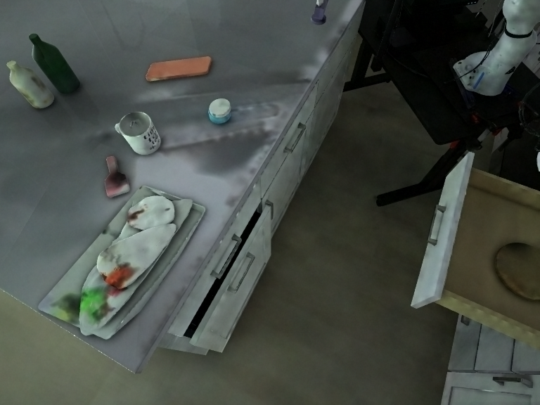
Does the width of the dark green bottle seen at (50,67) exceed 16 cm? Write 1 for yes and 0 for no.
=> 0
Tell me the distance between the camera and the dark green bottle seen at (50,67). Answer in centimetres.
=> 97.9 cm
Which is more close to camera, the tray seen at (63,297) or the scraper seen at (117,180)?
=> the tray
